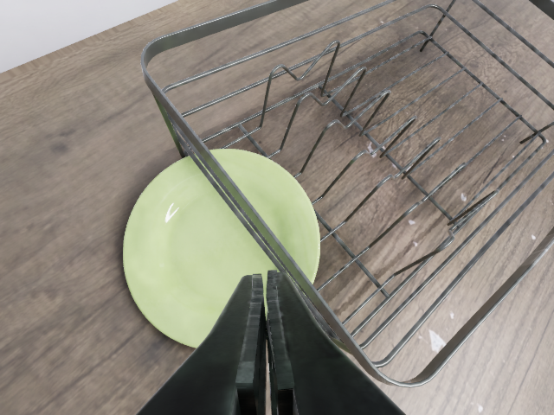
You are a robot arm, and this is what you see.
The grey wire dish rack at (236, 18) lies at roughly twenty-four centimetres from the camera.
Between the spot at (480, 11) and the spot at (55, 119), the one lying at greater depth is the spot at (480, 11).
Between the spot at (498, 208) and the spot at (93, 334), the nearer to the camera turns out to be the spot at (93, 334).
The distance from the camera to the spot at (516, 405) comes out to twenty-eight centimetres.
